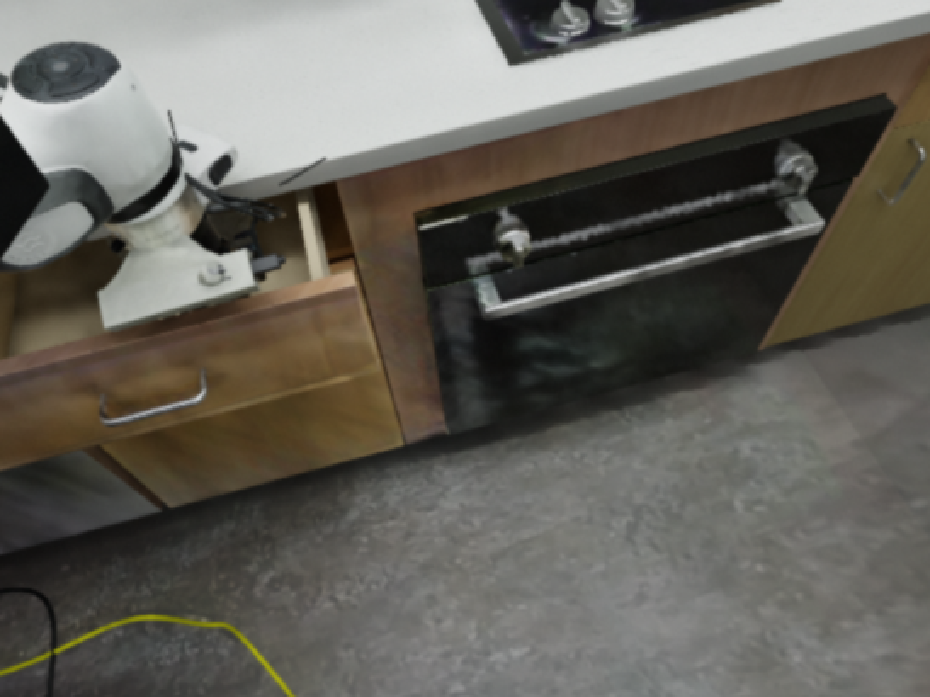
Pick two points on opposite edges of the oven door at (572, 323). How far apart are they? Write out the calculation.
Actual size ≈ 60.3 cm
Edges: (434, 356), (802, 271)
Size in pixels = sqrt((802 - 434)^2 + (356 - 271)^2) = 378 px
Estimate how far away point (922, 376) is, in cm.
140.7
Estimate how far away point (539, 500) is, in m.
1.35
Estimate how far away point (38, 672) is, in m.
1.26
